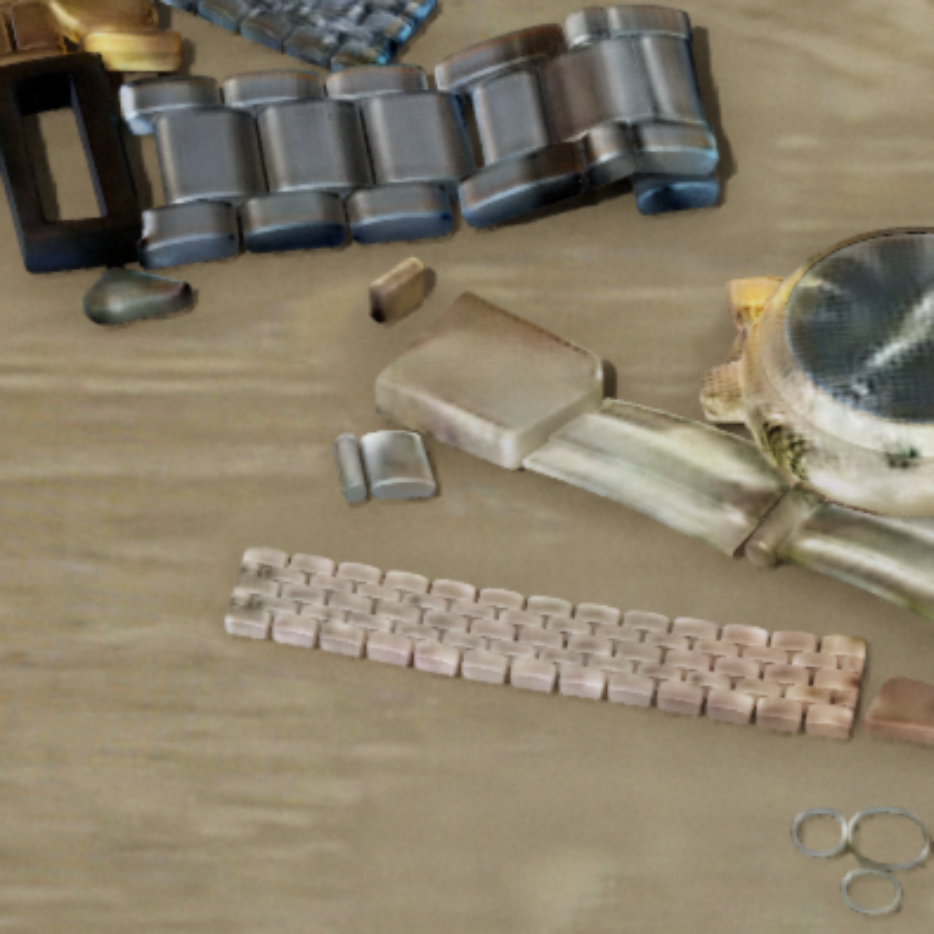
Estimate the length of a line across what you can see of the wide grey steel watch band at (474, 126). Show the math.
Actual size ≈ 5.1 cm
Endpoints: (158, 163), (702, 101)
Size in pixels = sqrt((702 - 158)^2 + (163 - 101)^2) = 548 px
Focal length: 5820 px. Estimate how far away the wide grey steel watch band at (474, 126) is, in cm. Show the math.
Depth = focal length * actual size / size in pixels = 5820 * 5.1 / 548 = 54.2 cm
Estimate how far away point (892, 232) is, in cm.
52.4
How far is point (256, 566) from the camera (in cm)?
50.9
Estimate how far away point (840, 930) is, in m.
0.477
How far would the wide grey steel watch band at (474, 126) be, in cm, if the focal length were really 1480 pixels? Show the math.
Depth = focal length * actual size / size in pixels = 1480 * 5.1 / 548 = 13.8 cm
